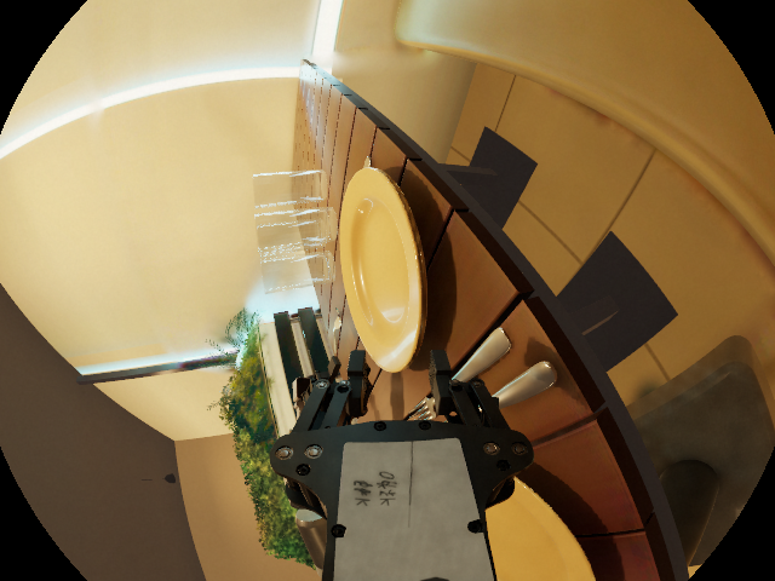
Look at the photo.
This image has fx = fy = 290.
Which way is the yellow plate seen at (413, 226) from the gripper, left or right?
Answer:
right
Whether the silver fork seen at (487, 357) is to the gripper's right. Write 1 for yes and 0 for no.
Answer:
1
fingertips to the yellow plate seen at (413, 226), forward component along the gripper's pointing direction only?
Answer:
~10.1 centimetres
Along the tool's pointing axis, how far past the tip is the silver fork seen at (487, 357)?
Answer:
~3.7 centimetres
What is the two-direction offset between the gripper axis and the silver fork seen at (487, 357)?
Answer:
6.5 centimetres right and 2.3 centimetres down
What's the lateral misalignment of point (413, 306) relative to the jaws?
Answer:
1.6 centimetres right
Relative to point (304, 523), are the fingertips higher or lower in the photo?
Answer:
higher
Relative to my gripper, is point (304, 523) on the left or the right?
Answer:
left
